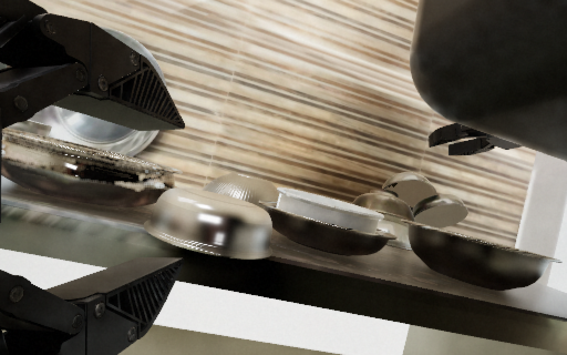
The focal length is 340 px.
Q1. Which sits nearest the claw tips: the smooth wide steel bowl @ (x=480, y=259) or the spot at pixel (x=92, y=170)? Reply in plain English.
A1. Comparing the smooth wide steel bowl @ (x=480, y=259) with the spot at pixel (x=92, y=170), the fingertips are nearer to the spot at pixel (x=92, y=170).

Q2. Q: lateral offset of the spot at pixel (x=340, y=241) from the end effector's fingertips. Use inches. Reply in plain English.
A2. For the fingers to line up with the spot at pixel (x=340, y=241), the hand should shift 3.9 in right.

Q3. Determine the left-right offset of the spot at pixel (x=320, y=241) from the fingertips. Use inches. Reply in plain English.
A3. For the fingers to line up with the spot at pixel (x=320, y=241), the hand should shift 3.1 in right.

Q4. I need the approach-axis distance from the fingertips to the spot at pixel (x=320, y=241). Use inches. Reply in plain English.
A4. The approach depth from the fingertips to the spot at pixel (x=320, y=241) is about 7.0 in.

Q5. Does pointing the jaws straight at the spot at pixel (x=320, y=241) require an upward or a downward shift in the gripper camera image? Reply in plain English.
A5. To aim directly at the spot at pixel (x=320, y=241), the end effector must shift, in its own camera frame, down.

Q6. image from the wrist: is it up or down to get on the spot at pixel (x=340, y=241)
Reply in plain English.
A6. In the camera picture, the vertical way to aim at the spot at pixel (x=340, y=241) is down.

